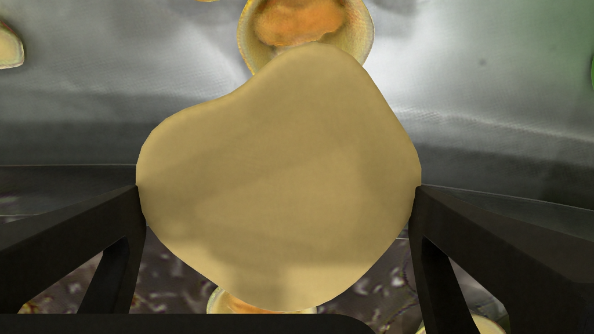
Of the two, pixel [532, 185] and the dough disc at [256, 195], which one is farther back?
pixel [532, 185]
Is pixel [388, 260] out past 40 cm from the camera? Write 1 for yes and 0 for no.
0
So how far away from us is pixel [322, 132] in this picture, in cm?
12.9 cm
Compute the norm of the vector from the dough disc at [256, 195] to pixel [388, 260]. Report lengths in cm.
16.5 cm
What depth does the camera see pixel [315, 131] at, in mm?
129 mm
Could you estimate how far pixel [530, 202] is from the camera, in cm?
25.7 cm
